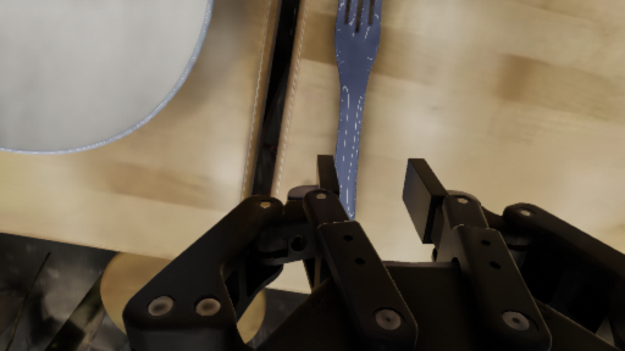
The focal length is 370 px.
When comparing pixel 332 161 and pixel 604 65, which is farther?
pixel 604 65

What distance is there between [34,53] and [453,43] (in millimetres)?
228

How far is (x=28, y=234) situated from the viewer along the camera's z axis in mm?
278

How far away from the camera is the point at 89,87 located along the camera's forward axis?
0.613 feet

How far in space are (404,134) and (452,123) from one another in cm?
3.1

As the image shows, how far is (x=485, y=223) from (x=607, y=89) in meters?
0.187

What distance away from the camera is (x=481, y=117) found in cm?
23.8

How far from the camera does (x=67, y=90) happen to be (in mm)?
187

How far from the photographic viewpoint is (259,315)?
0.644 m

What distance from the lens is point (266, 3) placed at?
0.209m

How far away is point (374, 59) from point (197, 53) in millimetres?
108

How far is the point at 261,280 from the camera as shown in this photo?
120mm

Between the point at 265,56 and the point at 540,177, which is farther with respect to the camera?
the point at 540,177

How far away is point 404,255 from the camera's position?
0.285m

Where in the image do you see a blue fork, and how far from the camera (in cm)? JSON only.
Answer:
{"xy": [363, 49], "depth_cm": 21.5}

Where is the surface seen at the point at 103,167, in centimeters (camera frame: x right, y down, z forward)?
(-14.3, -0.5, 25.4)

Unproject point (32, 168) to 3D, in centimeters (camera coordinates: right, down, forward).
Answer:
(-19.2, -0.5, 25.4)

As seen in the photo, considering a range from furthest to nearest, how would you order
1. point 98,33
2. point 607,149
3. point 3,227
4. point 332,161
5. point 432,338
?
point 3,227, point 607,149, point 98,33, point 332,161, point 432,338
